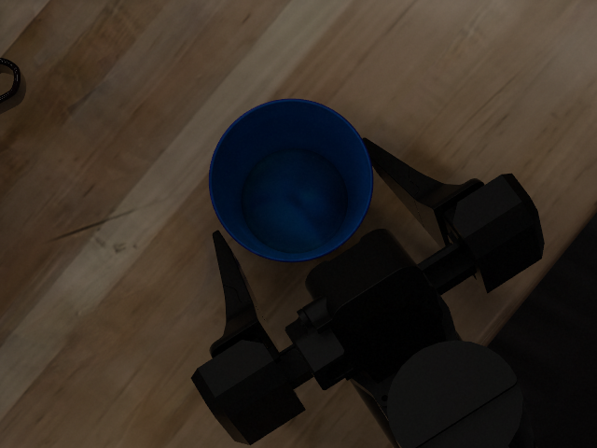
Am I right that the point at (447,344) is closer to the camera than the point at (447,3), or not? Yes.
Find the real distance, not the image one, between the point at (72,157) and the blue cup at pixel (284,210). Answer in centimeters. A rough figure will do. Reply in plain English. They're about 12 centimeters apart.
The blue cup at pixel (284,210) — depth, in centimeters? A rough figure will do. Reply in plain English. That's 93 centimeters.
